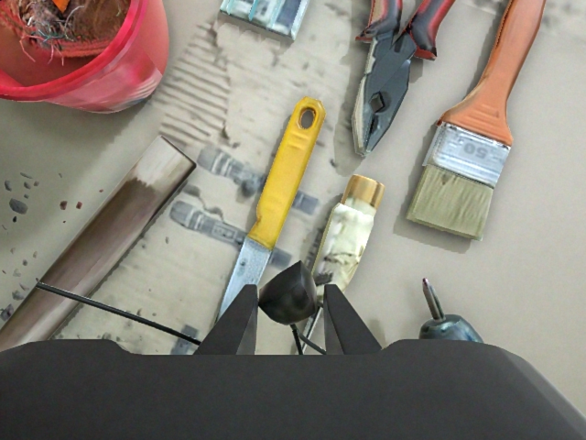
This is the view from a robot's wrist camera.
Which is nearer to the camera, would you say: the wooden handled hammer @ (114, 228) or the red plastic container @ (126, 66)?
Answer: The red plastic container.
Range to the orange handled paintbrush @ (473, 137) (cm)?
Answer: 27.8 cm.
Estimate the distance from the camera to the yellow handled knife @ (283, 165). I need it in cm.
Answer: 28.1 cm.
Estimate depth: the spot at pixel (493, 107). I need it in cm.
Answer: 27.9 cm.
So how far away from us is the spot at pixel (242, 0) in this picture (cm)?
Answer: 29.3 cm.
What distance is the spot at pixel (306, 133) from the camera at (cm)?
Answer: 28.1 cm.
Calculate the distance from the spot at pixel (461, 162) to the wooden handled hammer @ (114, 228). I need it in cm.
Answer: 24.3 cm.
